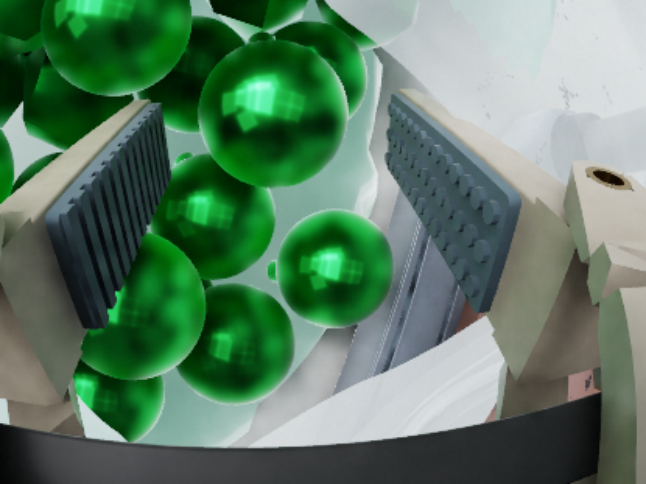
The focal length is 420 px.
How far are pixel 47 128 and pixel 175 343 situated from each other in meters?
0.07

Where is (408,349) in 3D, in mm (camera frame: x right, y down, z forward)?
(30, 37, 142)

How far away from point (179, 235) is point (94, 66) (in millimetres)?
49

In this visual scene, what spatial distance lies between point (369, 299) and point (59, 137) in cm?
10.2

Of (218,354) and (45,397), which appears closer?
(45,397)

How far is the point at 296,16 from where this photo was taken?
5.25 inches

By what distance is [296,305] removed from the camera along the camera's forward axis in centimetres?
12.6

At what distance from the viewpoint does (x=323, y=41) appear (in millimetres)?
115

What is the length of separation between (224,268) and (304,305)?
0.086ft

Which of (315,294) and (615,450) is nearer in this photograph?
(615,450)

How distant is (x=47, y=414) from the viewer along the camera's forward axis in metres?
0.04

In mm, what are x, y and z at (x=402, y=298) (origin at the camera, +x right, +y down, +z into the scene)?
(27, 19, 141)

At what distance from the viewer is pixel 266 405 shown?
0.490 ft

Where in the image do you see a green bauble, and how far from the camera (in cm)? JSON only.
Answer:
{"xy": [293, 128], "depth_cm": 8.8}

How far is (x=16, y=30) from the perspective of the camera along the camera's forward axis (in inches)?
2.96

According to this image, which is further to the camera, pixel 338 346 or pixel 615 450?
pixel 338 346

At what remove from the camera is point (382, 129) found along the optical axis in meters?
0.16

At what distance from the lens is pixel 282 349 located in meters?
0.12
